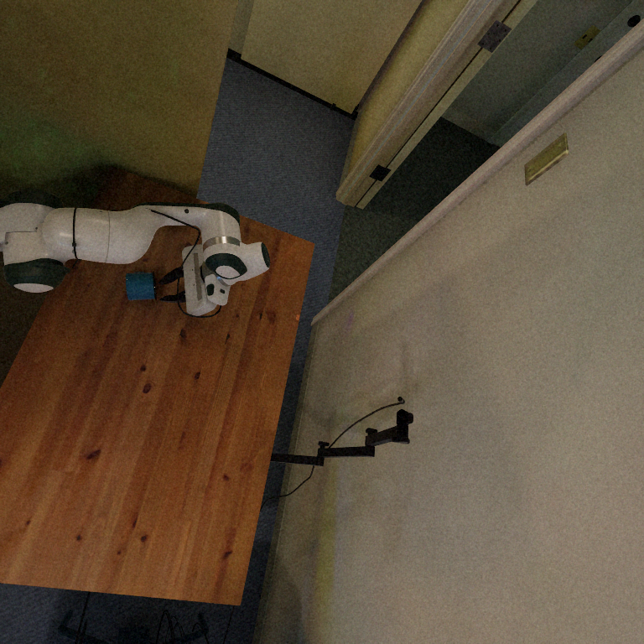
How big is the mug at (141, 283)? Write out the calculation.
True span: about 8.3 cm
Edges: (141, 271), (141, 299)
Apparent span = 299 - 271 = 28 px
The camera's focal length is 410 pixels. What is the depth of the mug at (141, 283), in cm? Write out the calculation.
Distance from the camera = focal length * true span / apparent span = 410 * 8.3 / 28 = 121.5 cm
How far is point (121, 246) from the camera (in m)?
0.84
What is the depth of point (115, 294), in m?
1.22
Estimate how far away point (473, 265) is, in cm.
106.9
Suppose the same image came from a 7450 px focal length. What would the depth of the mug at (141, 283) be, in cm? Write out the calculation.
Distance from the camera = focal length * true span / apparent span = 7450 * 8.3 / 28 = 2208.4 cm
